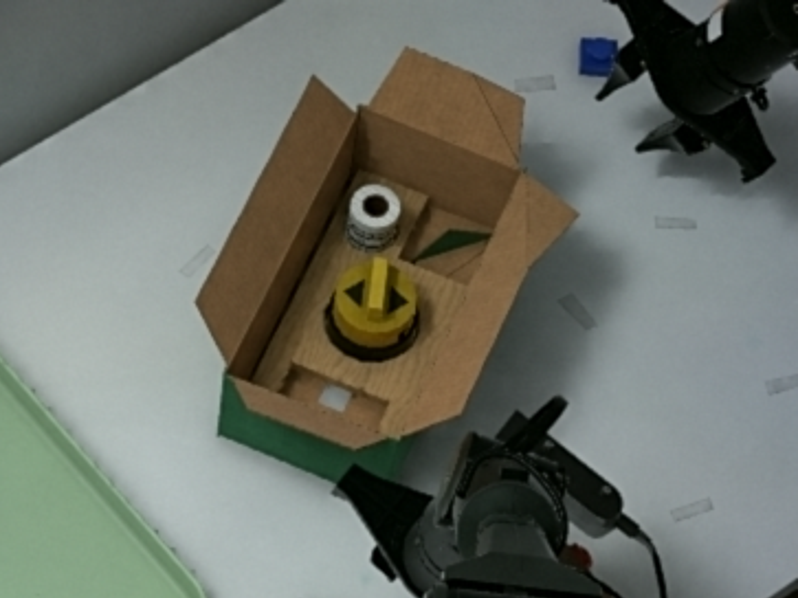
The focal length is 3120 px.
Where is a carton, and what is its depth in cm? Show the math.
Position in the image: (475, 227)
Edge pixels: (280, 461), (481, 77)
Span in the image = √((481 - 280)² + (461 - 77)²) = 433 px
Physical span ≈ 29.5 cm
Depth = focal length × physical span / span in the image = 3120 × 29.5 / 433 = 212.6 cm
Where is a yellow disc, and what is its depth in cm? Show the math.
Position in the image: (388, 300)
Edge pixels: (343, 336), (404, 275)
Span in the image = √((404 - 343)² + (336 - 275)²) = 86 px
Physical span ≈ 5.9 cm
Depth = focal length × physical span / span in the image = 3120 × 5.9 / 86 = 214.0 cm
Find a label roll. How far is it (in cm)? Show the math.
Position in the image: (374, 236)
Edge pixels: (365, 252), (380, 185)
Span in the image = √((380 - 365)² + (252 - 185)²) = 69 px
Physical span ≈ 4.8 cm
Depth = focal length × physical span / span in the image = 3120 × 4.8 / 69 = 217.0 cm
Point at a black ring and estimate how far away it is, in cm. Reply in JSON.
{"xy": [366, 352], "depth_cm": 212.9}
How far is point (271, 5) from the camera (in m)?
2.310
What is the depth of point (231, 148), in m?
2.231
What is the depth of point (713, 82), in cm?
207.8
